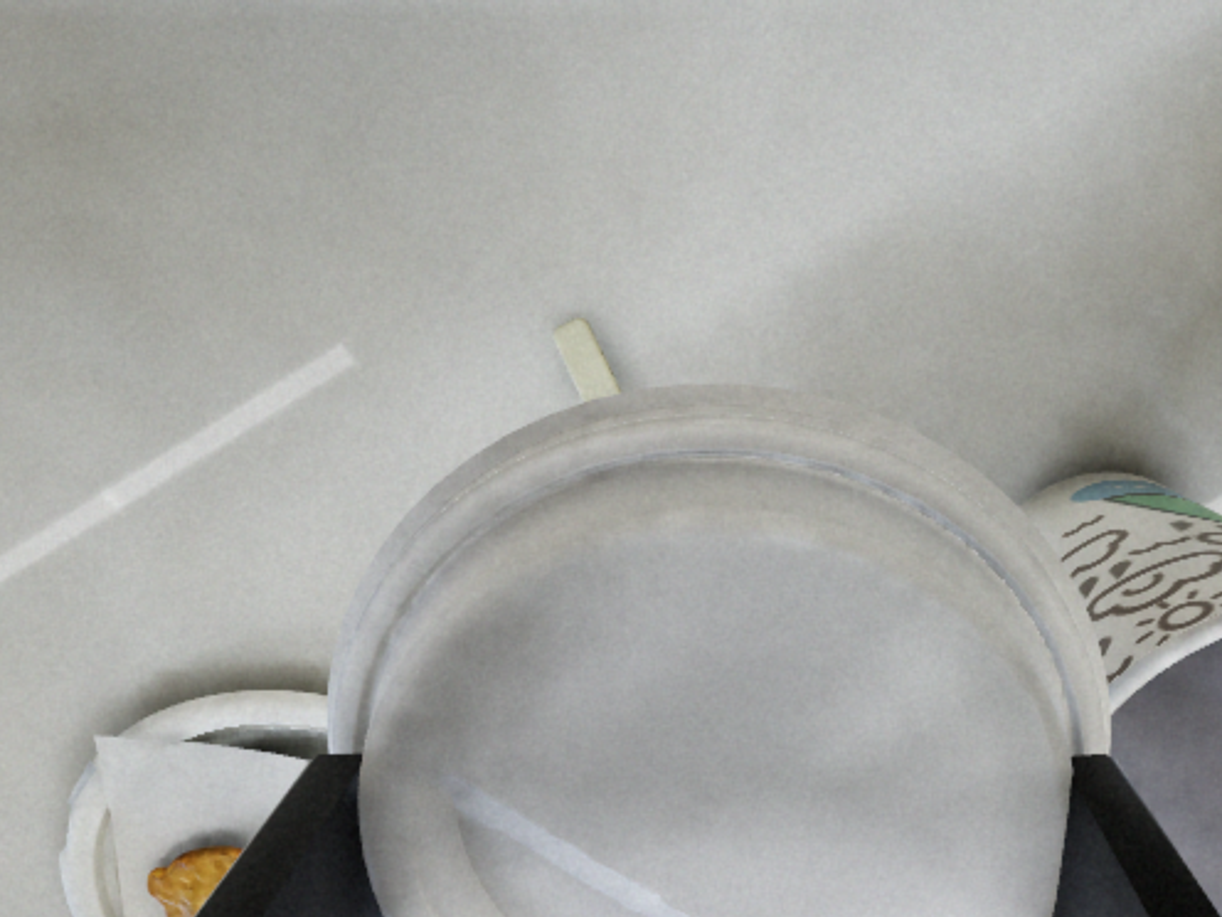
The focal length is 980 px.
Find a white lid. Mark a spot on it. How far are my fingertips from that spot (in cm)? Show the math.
Where the fingertips would meet: at (721, 782), depth ≈ 12.0 cm
White lid: at (819, 718), depth ≈ 9.7 cm
Forward = object depth − fingertip depth = 9.7 − 12.0 = -2.3 cm
Right of the fingertips ≈ 1.0 cm
Down from the fingertips ≈ -1.1 cm
Total distance = √(forward² + right² + down²) = √((-2.3)² + 1.0² + (-1.1)²) = 2.7 cm
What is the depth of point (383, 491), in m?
0.27
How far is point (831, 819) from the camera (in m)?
0.10
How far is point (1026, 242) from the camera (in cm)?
23.7
